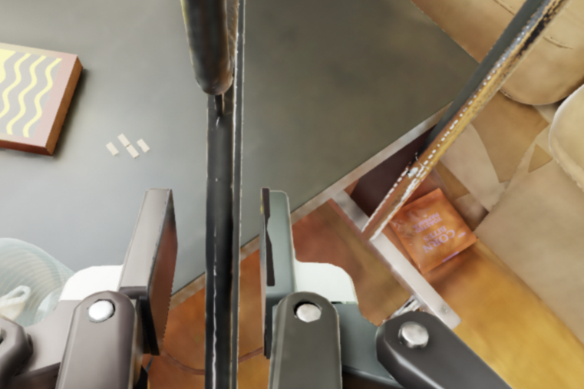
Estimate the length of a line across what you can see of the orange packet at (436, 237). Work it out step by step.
Real span ≈ 11.6 cm
Opposite edges: (413, 201), (450, 257)
Apparent span = sqrt((450 - 413)^2 + (257 - 201)^2) = 67 px
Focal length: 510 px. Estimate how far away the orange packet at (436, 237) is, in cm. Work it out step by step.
Depth = focal length * real span / apparent span = 510 * 11.6 / 67 = 88.3 cm
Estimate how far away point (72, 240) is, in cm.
43.9
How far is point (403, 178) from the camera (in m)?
0.584
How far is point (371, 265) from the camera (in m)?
0.887
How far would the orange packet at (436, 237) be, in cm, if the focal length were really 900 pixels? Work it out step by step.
Depth = focal length * real span / apparent span = 900 * 11.6 / 67 = 155.8 cm
